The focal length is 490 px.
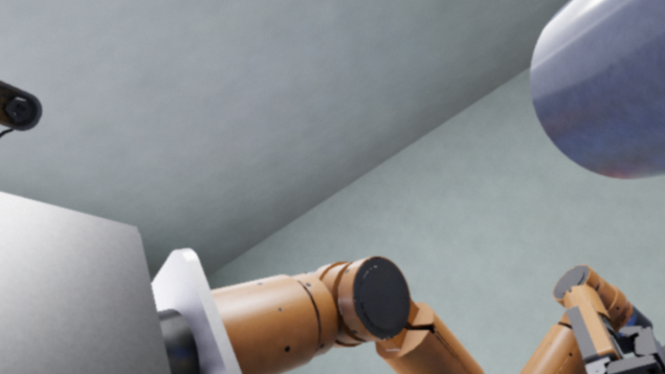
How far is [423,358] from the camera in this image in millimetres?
693

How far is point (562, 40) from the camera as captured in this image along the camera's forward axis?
15.8 cm

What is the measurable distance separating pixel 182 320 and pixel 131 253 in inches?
3.95

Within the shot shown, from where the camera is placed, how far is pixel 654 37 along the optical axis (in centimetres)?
11.5

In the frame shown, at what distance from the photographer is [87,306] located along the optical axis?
0.443 meters

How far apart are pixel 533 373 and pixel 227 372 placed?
498 mm

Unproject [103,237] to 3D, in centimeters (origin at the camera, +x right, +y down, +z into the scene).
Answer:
(-23.6, 5.3, 50.8)

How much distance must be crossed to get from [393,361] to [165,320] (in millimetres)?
332

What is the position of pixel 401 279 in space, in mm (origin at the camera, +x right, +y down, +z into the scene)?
(106, 142, 745)

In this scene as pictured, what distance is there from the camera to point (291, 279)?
683 mm

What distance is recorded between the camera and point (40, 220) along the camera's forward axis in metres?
0.457

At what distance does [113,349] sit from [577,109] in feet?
1.406

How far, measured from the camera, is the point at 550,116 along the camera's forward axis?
17.3 cm

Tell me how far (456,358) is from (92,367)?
503 millimetres

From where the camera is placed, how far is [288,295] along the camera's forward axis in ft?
2.122

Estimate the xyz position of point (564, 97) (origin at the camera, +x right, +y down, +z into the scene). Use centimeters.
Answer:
(7.5, -2.9, 16.0)

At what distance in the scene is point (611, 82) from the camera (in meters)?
0.135
